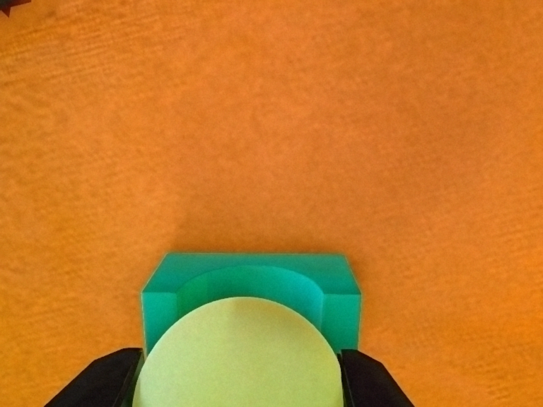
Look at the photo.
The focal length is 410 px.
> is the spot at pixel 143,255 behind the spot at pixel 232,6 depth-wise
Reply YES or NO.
YES
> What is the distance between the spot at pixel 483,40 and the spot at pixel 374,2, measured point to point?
1.4 inches
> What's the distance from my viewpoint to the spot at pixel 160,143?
5.2 inches
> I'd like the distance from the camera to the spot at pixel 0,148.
5.2 inches
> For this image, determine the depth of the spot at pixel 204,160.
5.3 inches
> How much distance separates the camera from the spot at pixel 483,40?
4.8 inches
